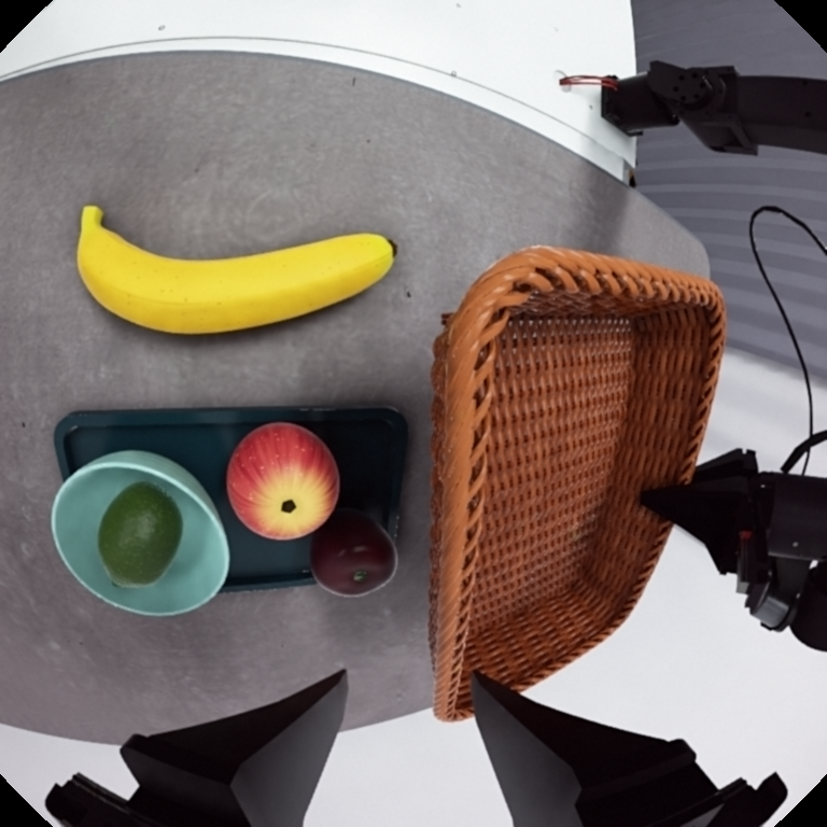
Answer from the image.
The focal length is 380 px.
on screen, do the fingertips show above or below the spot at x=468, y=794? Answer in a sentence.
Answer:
The fingertips appear above the spot at x=468, y=794 in the image.
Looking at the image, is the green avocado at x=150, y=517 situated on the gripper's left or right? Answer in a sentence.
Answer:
The lateral correction needed for the green avocado at x=150, y=517 is to the left.
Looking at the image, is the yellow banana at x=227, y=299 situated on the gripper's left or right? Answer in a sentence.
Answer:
The lateral correction needed for the yellow banana at x=227, y=299 is to the left.
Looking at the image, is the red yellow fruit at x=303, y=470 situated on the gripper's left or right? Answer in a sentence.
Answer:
The lateral correction needed for the red yellow fruit at x=303, y=470 is to the left.
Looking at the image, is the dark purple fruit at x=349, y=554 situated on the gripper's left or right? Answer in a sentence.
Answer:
The lateral correction needed for the dark purple fruit at x=349, y=554 is to the left.
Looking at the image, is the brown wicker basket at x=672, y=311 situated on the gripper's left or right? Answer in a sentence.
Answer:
The lateral correction needed for the brown wicker basket at x=672, y=311 is to the right.
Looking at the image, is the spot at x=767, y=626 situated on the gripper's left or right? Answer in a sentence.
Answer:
The lateral correction needed for the spot at x=767, y=626 is to the right.
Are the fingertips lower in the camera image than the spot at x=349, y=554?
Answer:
Yes.
